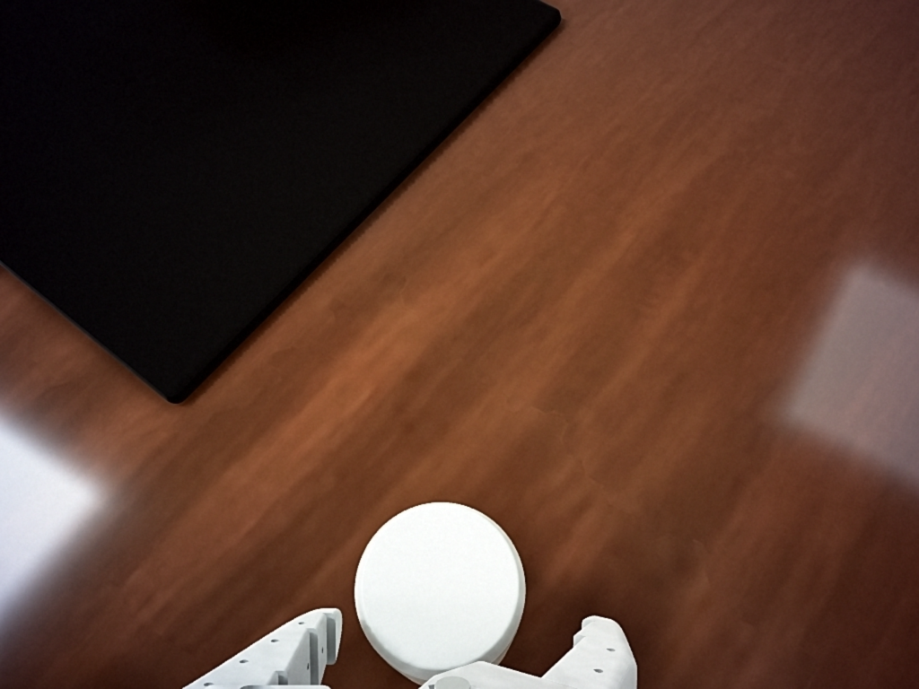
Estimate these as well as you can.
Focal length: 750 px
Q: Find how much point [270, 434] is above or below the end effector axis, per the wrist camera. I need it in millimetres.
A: up: 26 mm
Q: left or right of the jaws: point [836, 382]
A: right
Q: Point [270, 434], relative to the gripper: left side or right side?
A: left
